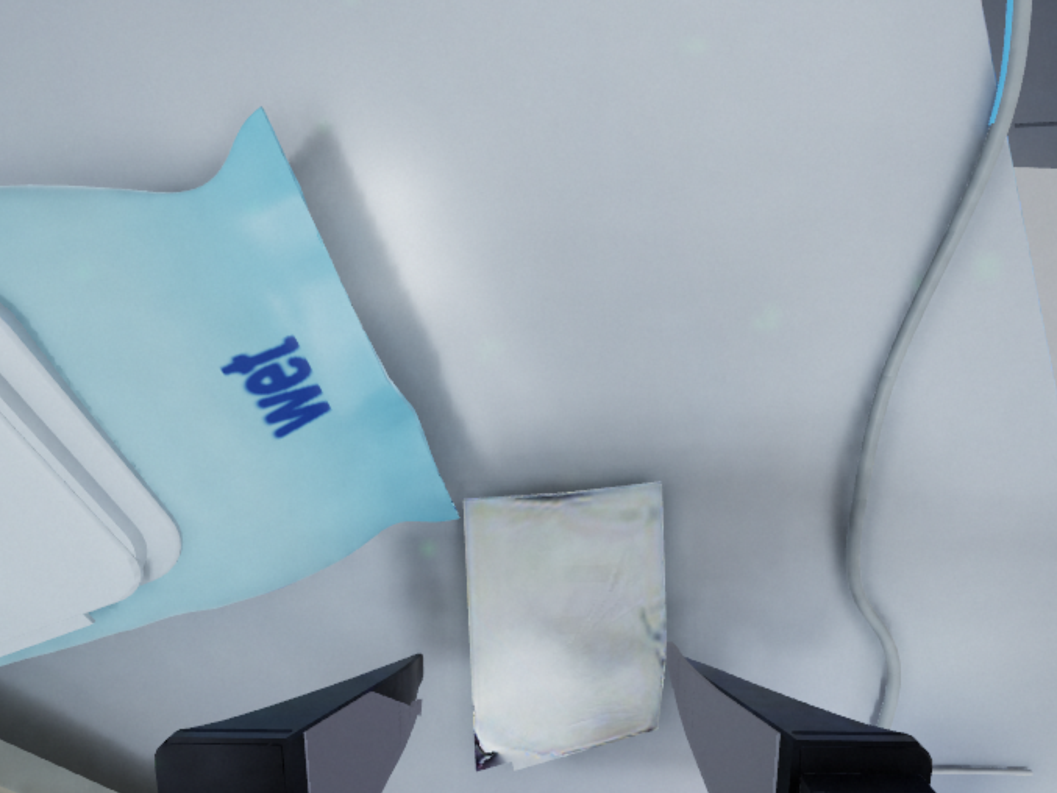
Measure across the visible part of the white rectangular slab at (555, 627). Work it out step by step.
Actual span ≈ 7.3 cm
Endpoints: (470, 631), (666, 622)
Span in the image = √((666 − 470)² + (631 − 622)²) = 196 px
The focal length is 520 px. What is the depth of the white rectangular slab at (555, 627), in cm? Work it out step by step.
Depth = focal length × actual span ÷ span in the image = 520 × 7.3 ÷ 196 = 19.4 cm
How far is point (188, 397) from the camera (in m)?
0.120
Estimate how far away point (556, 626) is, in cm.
18.9
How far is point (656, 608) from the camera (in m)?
0.188
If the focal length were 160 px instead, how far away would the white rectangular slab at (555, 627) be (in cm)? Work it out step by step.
Depth = focal length × actual span ÷ span in the image = 160 × 7.3 ÷ 196 = 6.0 cm
